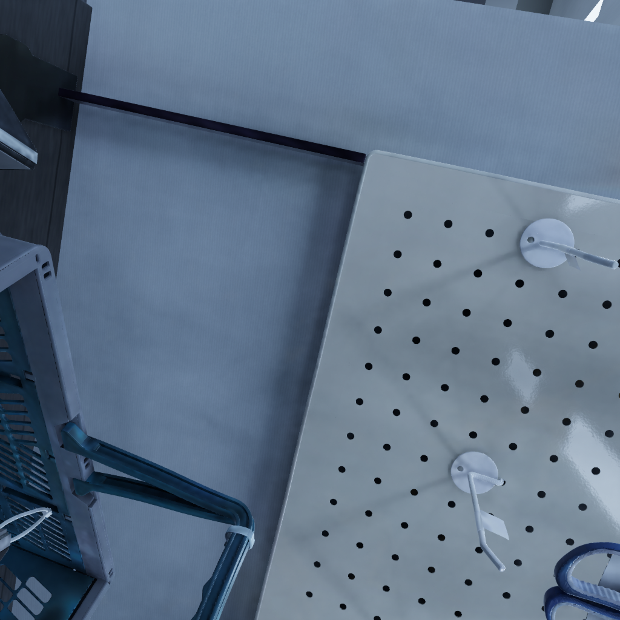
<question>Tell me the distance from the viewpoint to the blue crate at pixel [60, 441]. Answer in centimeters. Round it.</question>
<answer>30</answer>
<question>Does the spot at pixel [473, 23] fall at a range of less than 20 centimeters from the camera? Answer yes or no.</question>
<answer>No</answer>
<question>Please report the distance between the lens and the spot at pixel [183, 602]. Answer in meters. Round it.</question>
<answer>0.49</answer>
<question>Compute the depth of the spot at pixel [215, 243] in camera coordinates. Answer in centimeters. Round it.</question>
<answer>43</answer>
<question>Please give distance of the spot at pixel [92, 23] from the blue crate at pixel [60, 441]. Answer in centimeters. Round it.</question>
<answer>34</answer>
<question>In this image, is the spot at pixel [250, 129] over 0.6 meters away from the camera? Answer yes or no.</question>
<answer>No</answer>
